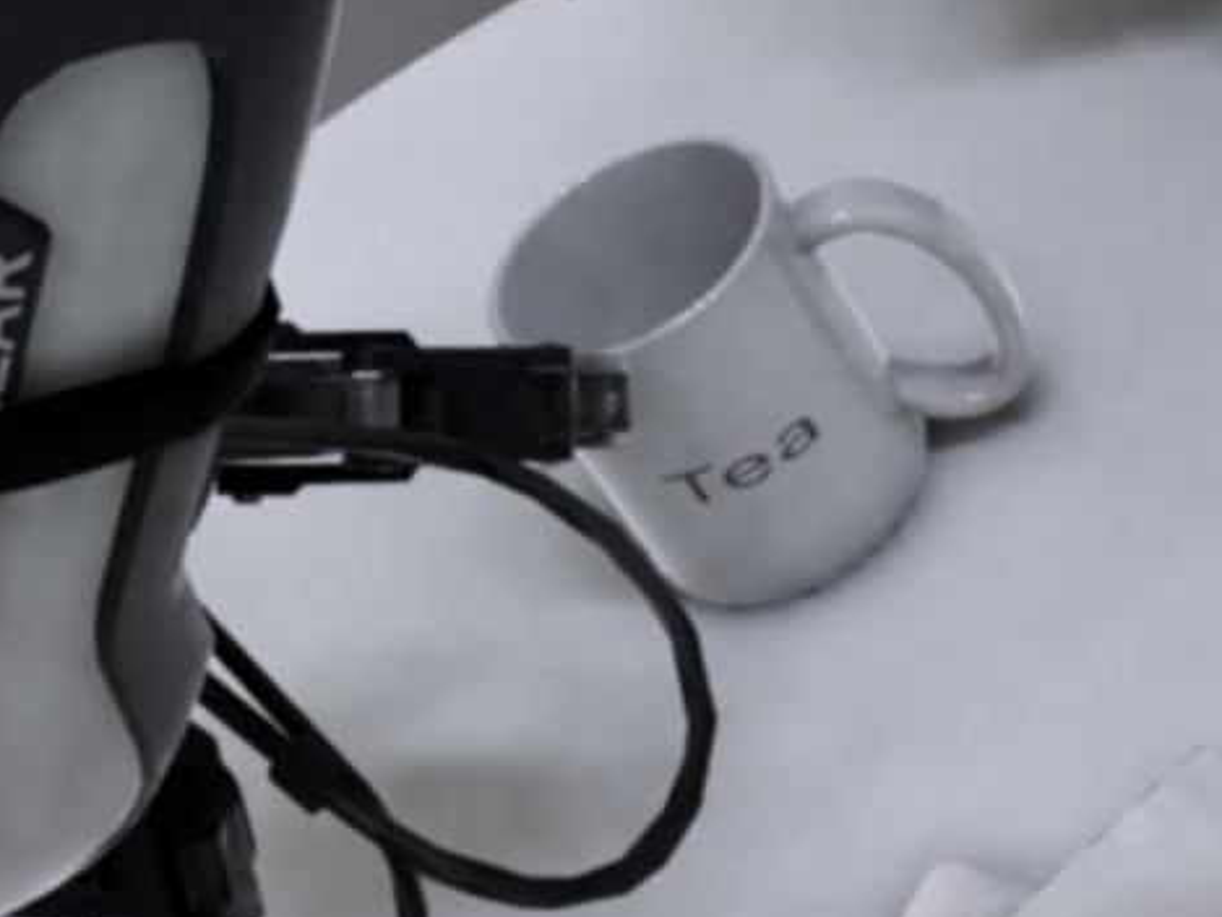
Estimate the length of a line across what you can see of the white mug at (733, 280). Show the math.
Physical span ≈ 11.7 cm
Opposite edges: (636, 145), (900, 512)
Apparent span = √((900 − 636)² + (512 − 145)²) = 452 px
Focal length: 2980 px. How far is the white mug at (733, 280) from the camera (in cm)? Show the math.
Distance = focal length × physical span / apparent span = 2980 × 11.7 / 452 = 77.1 cm
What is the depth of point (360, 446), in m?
0.573
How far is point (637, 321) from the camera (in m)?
0.813
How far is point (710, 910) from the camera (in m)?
0.716
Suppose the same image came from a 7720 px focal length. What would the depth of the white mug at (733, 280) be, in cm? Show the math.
Distance = focal length × physical span / apparent span = 7720 × 11.7 / 452 = 199.8 cm
